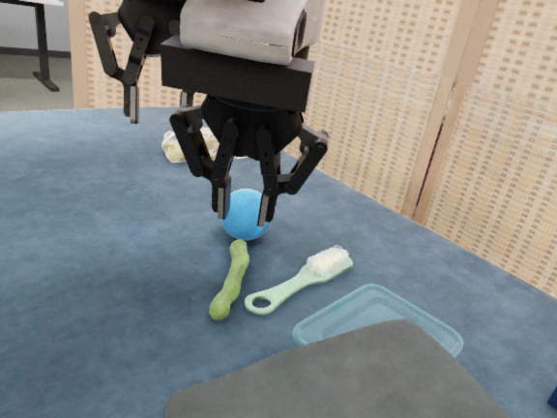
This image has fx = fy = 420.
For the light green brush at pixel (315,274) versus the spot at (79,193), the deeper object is the spot at (79,193).
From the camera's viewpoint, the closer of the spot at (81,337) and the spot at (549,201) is the spot at (81,337).
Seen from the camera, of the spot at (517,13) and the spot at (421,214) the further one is the spot at (421,214).
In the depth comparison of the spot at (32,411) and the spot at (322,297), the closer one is the spot at (32,411).
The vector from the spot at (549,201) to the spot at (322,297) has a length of fifty centimetres.
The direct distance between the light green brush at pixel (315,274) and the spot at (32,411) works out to twenty-seven centimetres.
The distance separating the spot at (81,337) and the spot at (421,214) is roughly seventy-two centimetres.
